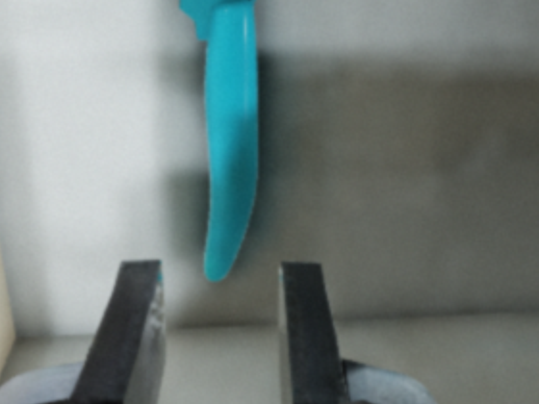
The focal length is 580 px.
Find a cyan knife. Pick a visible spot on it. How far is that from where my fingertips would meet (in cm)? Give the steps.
Where the fingertips would meet: at (220, 304), depth ≈ 11.0 cm
Cyan knife: at (226, 166), depth ≈ 20.7 cm
Ahead = object depth - fingertip depth = 20.7 - 11.0 = 9.7 cm
Right of the fingertips ≈ -0.2 cm
Down from the fingertips ≈ -2.5 cm
Straight-line distance = sqrt(ahead^2 + right^2 + down^2) = sqrt(9.7^2 + (-0.2)^2 + (-2.5)^2) = 10.0 cm
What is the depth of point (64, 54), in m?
0.202
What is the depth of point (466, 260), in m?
0.247
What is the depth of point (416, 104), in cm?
21.9
